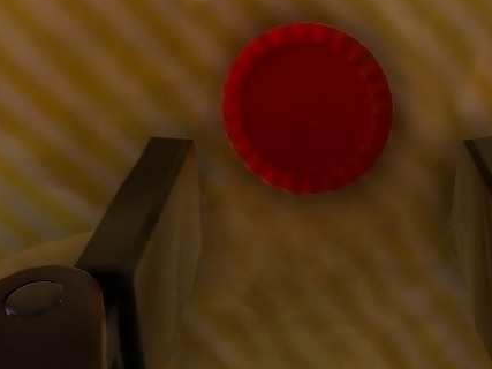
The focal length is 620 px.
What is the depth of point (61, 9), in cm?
11.2
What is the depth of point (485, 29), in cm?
12.1
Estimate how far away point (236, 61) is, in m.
0.12
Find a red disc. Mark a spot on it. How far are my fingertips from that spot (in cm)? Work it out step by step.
Where the fingertips would meet: at (327, 181), depth: about 10.5 cm
Red disc: at (319, 93), depth: about 11.6 cm
Forward = object depth - fingertip depth = 11.6 - 10.5 = 1.1 cm
Right of the fingertips: about -0.1 cm
Down from the fingertips: about -1.5 cm
Total distance = sqrt(forward^2 + right^2 + down^2) = sqrt(1.1^2 + (-0.1)^2 + (-1.5)^2) = 1.9 cm
